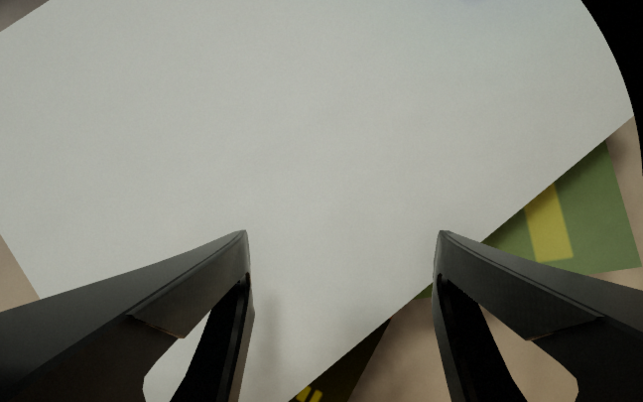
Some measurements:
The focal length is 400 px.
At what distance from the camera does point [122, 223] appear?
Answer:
154 millimeters
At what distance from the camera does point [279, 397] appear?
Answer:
141 millimeters
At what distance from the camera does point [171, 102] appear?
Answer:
163 millimeters
